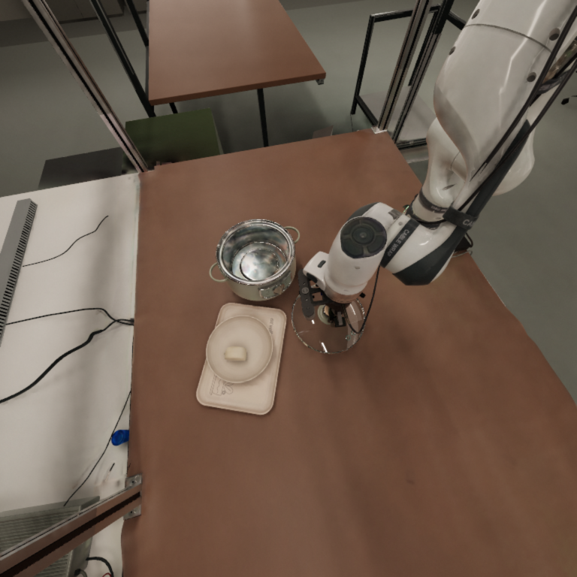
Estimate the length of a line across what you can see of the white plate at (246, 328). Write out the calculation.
Actual size ≈ 19.8 cm
Opposite edges: (239, 315), (239, 382)
Size in the image = 382 - 315 = 67 px
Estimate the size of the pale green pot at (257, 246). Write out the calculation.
Actual size ≈ 25.8 cm
Opposite edges: (216, 247), (295, 270)
Size in the image = √((295 - 216)² + (270 - 247)²) = 82 px
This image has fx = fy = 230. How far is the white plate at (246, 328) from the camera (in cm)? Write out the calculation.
Depth = focal length · actual size / size in the image = 230 · 19.8 / 67 = 68.0 cm
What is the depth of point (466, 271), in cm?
82.6
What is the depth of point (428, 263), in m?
0.374
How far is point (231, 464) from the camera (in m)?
0.595
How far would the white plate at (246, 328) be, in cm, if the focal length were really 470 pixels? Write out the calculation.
Depth = focal length · actual size / size in the image = 470 · 19.8 / 67 = 138.9 cm
